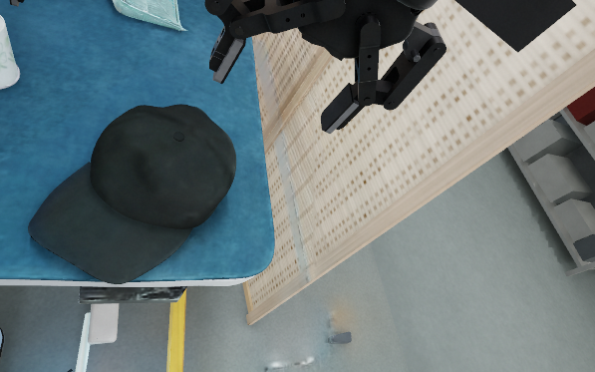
* **greater camera distance (the black baseball cap located at (183, 155), point (229, 34)):** the black baseball cap located at (183, 155)
* **greater camera distance (point (29, 49), point (569, 19)):** point (29, 49)
* **depth reading for point (245, 268):** 52.7 centimetres
* **point (562, 45) camera range:** 47.1 centimetres
* **sensor-to-point (227, 199) distance:** 57.5 centimetres
